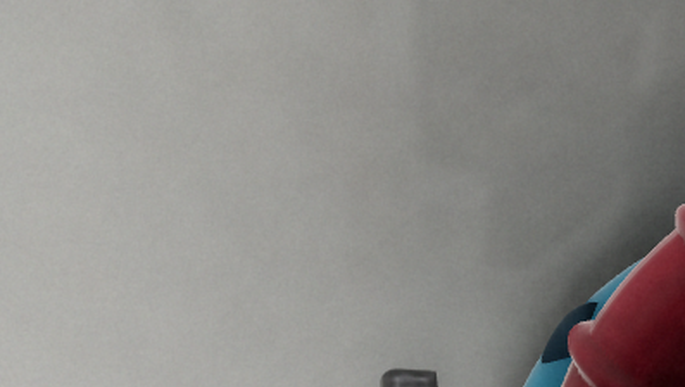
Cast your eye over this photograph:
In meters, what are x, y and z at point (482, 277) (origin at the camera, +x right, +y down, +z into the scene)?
(0.022, 0.013, 0.208)

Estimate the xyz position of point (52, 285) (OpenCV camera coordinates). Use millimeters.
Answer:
(-45, 14, 211)

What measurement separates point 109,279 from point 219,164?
2.6 cm

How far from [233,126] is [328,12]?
23 millimetres

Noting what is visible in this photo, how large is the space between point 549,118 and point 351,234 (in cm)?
3.5

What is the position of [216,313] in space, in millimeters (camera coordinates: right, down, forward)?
(-20, 19, 212)

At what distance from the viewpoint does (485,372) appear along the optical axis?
8.45 inches

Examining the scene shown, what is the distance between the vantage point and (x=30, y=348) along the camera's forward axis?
0.216 metres

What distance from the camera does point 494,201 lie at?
20.3 centimetres

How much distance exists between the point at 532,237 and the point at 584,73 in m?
0.027

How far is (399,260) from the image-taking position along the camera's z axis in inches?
8.15

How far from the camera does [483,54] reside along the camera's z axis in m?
0.193

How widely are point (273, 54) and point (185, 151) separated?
2.0cm

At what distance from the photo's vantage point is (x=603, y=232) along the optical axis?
0.669 ft

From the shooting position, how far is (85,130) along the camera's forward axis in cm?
20.0

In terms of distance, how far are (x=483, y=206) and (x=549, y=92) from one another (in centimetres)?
2.0

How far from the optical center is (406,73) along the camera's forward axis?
0.195m

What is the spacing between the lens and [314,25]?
0.193 metres
